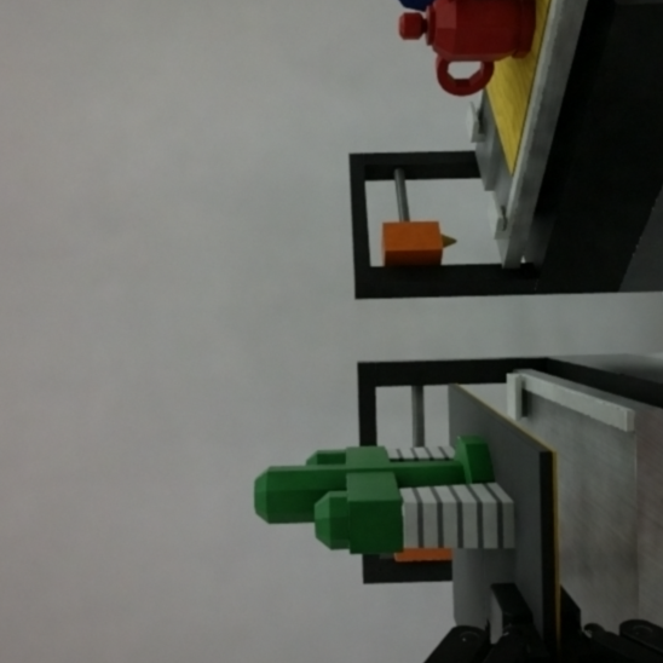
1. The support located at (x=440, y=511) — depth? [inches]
7.1
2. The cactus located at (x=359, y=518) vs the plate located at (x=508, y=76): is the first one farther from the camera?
nope
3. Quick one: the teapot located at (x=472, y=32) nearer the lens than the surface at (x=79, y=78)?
yep
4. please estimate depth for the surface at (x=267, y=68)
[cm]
68.0
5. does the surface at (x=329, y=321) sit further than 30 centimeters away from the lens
yep
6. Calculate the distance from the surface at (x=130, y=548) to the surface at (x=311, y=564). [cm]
13.7
